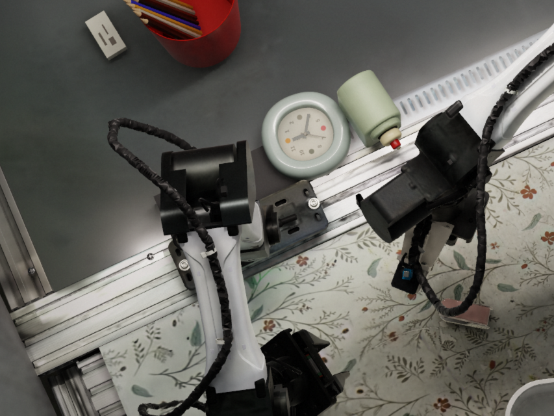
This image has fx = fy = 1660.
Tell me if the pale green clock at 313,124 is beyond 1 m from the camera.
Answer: Yep.
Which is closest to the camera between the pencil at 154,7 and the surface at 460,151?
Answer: The surface at 460,151.
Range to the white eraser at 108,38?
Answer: About 2.19 m.
